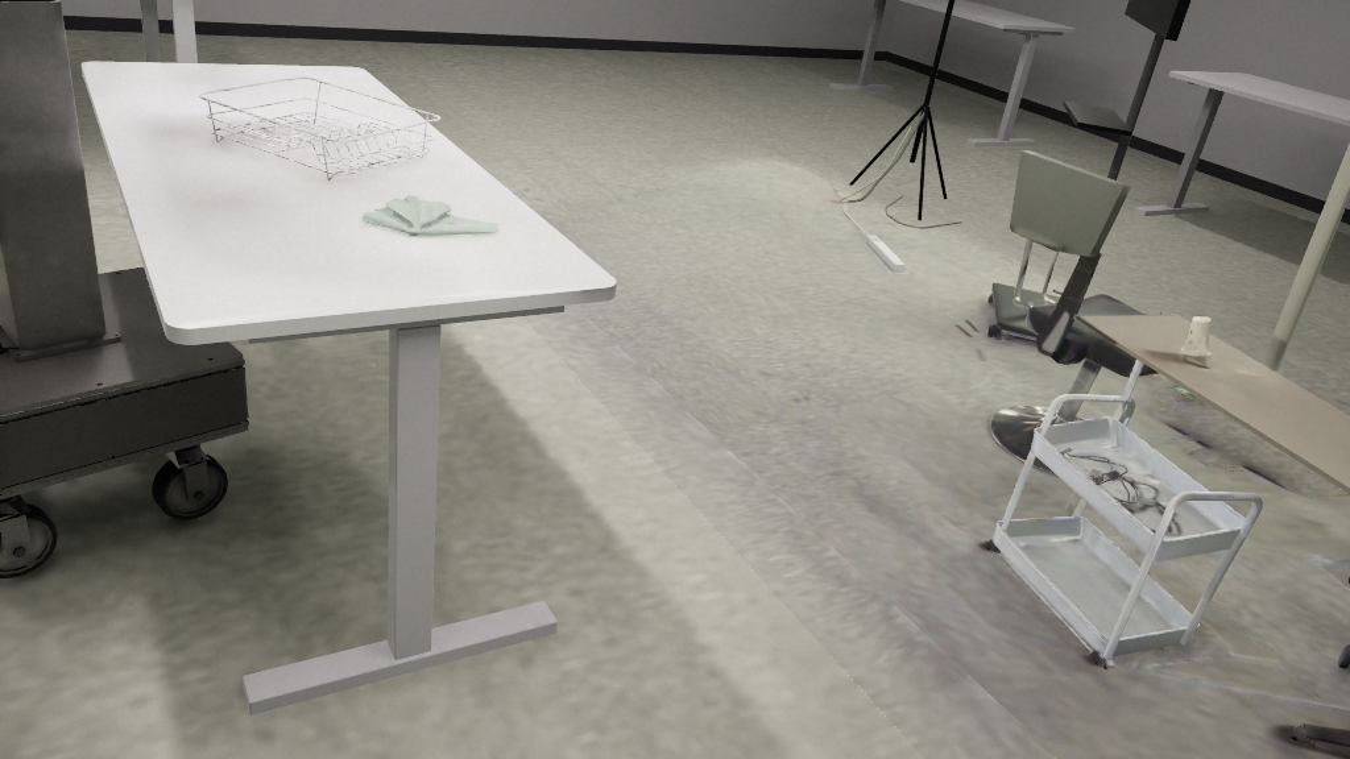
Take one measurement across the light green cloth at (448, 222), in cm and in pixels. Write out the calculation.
Real size ≈ 21.2 cm
Opposite edges: (383, 207), (490, 233)
Apparent size = √((490 − 383)² + (233 − 207)²) = 110 px
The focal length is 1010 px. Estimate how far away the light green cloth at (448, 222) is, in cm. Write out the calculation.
Depth = focal length × real size ÷ apparent size = 1010 × 21.2 ÷ 110 = 194.7 cm
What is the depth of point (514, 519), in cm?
236.4
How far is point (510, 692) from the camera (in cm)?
189.2
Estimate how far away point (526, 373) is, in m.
3.007
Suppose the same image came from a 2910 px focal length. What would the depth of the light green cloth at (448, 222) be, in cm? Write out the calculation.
Depth = focal length × real size ÷ apparent size = 2910 × 21.2 ÷ 110 = 560.8 cm
